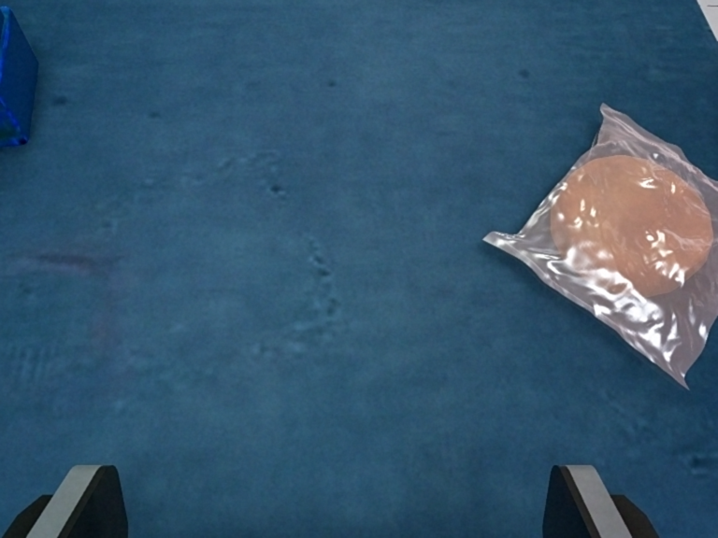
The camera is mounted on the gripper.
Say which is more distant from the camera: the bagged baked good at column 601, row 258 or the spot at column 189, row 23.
the spot at column 189, row 23

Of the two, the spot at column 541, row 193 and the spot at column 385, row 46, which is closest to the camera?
the spot at column 541, row 193

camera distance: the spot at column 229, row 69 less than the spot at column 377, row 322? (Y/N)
N

